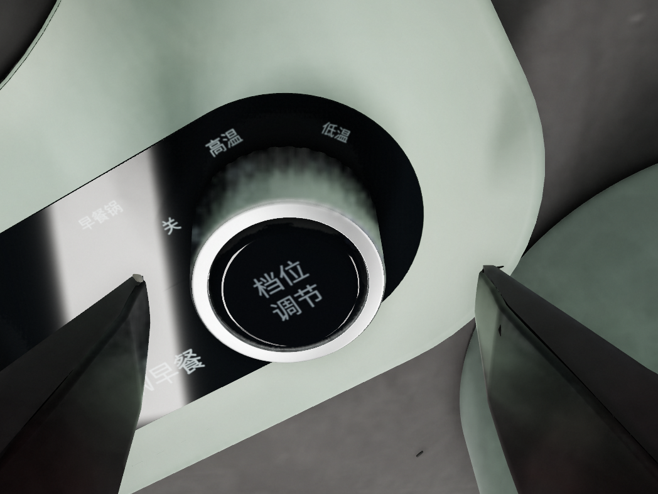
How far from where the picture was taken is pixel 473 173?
0.485 feet

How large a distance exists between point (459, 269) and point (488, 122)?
3.1 centimetres

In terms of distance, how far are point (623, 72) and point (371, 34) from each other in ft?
0.304

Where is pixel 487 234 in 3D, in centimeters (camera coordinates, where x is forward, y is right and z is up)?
(15.5, 3.0, 0.2)

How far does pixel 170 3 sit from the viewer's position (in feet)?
0.421

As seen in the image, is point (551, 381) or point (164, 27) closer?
point (551, 381)

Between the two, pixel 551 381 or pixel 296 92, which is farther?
pixel 296 92

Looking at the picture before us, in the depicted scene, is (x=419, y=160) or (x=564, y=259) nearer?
(x=419, y=160)

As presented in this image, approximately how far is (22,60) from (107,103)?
1.5cm

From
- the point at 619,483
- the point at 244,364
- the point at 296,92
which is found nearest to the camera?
the point at 619,483

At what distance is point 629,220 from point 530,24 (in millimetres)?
53

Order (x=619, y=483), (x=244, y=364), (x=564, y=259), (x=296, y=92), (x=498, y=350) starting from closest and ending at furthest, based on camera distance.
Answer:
(x=619, y=483)
(x=498, y=350)
(x=296, y=92)
(x=244, y=364)
(x=564, y=259)

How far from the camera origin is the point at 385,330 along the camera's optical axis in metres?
0.165

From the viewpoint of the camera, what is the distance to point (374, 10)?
0.431ft

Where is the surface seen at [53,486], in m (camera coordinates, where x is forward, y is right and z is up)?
(0.092, -0.031, -0.027)

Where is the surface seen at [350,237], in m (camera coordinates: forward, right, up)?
(0.131, 0.003, 0.001)

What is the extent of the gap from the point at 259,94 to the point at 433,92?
30mm

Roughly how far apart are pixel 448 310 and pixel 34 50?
0.090 meters

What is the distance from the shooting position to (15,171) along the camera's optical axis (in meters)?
0.141

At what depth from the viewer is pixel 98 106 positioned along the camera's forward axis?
0.447ft

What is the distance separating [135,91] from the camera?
135mm

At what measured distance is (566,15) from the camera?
0.626 feet

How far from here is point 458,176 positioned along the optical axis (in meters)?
0.148
